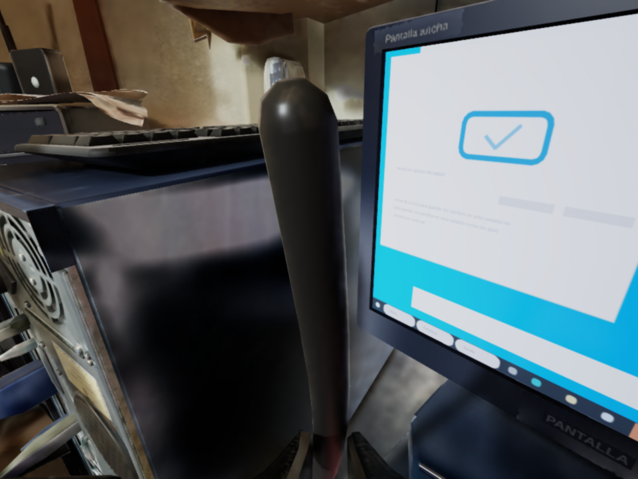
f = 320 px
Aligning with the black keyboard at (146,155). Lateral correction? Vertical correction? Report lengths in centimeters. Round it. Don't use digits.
Left by eleven centimetres; up by eight centimetres
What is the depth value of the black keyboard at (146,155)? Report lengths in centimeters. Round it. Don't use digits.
Nineteen centimetres
